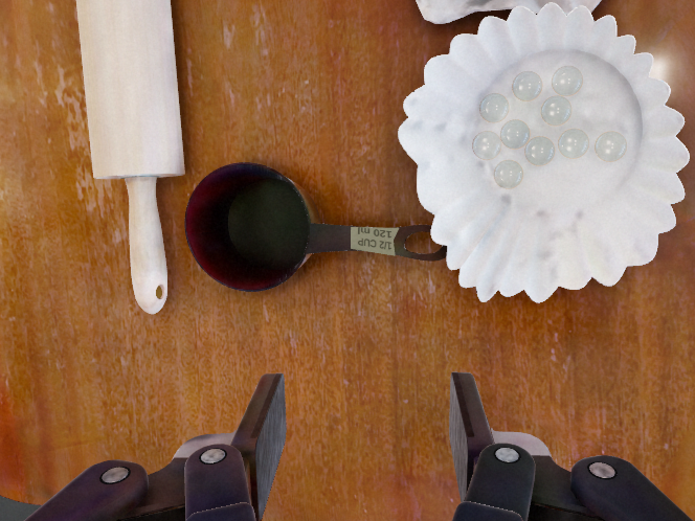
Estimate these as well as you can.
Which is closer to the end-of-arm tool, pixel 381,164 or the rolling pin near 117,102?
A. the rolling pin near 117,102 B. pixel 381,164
B.
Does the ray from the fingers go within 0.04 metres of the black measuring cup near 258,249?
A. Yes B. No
B.
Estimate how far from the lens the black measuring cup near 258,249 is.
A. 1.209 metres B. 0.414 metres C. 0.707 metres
B.
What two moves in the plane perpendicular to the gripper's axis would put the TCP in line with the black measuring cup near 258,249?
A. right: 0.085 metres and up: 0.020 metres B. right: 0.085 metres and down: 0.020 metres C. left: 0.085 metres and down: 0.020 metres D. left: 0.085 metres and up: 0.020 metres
C.
